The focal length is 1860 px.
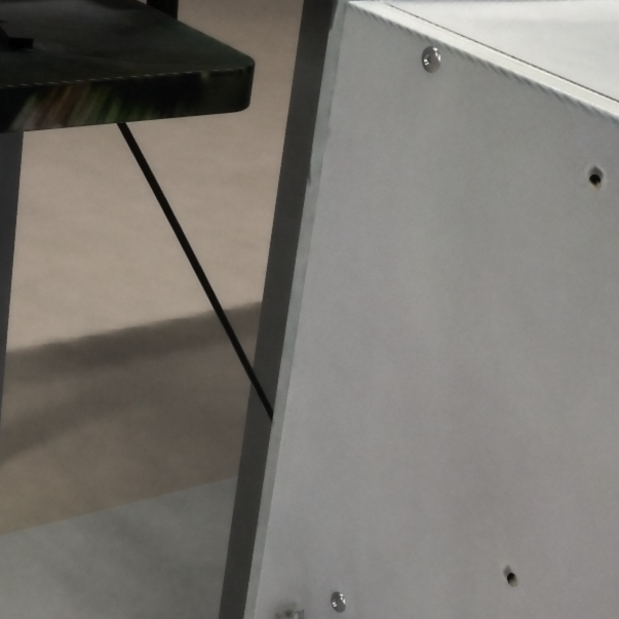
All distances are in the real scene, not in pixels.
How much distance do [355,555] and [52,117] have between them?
0.743 feet

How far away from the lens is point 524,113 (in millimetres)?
615

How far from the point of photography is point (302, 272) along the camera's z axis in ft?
2.38

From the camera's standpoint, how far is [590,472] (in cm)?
61.5

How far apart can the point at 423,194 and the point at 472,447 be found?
0.09 meters

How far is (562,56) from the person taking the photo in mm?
647

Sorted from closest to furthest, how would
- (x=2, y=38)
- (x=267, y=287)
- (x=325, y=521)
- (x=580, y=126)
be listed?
1. (x=580, y=126)
2. (x=325, y=521)
3. (x=2, y=38)
4. (x=267, y=287)

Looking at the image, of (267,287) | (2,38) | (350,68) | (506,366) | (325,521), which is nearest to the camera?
(506,366)

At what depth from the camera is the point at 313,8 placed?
1.41 metres

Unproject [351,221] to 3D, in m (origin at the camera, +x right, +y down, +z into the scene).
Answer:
(0.016, -0.033, 0.691)

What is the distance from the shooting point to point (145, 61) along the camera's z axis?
32.49 inches

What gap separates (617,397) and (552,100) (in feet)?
0.32

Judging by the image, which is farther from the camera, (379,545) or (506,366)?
(379,545)

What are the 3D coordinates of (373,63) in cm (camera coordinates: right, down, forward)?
(2.3, -8.9, 67.0)

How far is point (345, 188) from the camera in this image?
0.69 meters

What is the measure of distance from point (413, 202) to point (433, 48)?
56 mm

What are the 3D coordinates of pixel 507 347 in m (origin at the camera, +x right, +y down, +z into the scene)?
(0.068, 0.013, 0.637)

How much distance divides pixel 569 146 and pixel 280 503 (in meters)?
0.22

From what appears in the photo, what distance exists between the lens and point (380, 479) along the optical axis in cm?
70.0

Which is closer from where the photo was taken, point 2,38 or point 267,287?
point 2,38

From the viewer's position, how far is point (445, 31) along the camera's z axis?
654 millimetres

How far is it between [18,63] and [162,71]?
6.3 cm

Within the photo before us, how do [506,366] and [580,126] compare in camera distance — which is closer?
[580,126]
